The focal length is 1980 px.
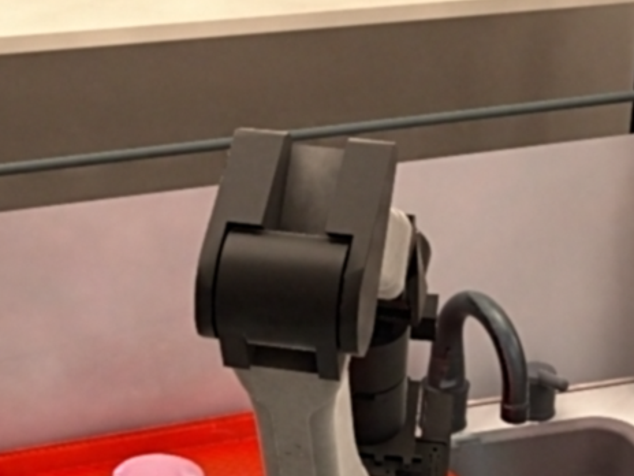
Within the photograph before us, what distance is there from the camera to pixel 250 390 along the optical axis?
1.11 metres

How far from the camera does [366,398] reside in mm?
1381

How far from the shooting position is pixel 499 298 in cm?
173.1

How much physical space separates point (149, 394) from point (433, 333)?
277mm

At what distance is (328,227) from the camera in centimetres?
106.4

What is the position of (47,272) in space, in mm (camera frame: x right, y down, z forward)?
(-212, 27, 1546)

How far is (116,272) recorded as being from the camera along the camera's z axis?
1.57m

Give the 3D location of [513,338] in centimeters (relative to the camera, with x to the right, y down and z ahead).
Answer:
(15.4, 8.0, 157.8)

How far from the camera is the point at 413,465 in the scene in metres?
1.41

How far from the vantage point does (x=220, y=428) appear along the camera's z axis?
1646 mm

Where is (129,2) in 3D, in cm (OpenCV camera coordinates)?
(-27.6, -34.6, 291.2)

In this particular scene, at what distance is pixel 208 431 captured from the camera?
164.2 cm

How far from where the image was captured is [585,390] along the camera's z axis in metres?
1.78
